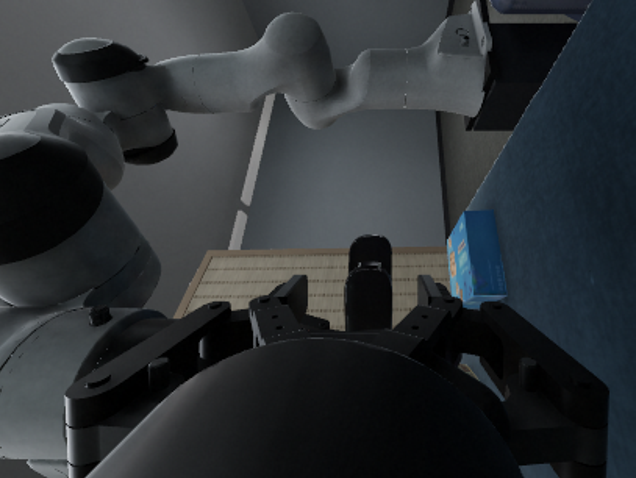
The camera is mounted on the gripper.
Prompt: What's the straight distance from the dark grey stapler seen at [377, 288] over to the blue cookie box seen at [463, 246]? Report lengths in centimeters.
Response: 37 centimeters

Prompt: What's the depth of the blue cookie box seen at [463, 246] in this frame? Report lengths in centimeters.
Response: 47 centimeters

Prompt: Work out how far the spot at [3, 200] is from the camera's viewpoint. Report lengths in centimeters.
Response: 23 centimeters

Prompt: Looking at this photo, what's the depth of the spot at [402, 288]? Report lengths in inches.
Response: 46 inches

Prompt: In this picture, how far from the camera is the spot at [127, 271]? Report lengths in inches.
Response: 12 inches

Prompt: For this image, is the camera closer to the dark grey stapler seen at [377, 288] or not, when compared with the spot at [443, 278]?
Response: yes

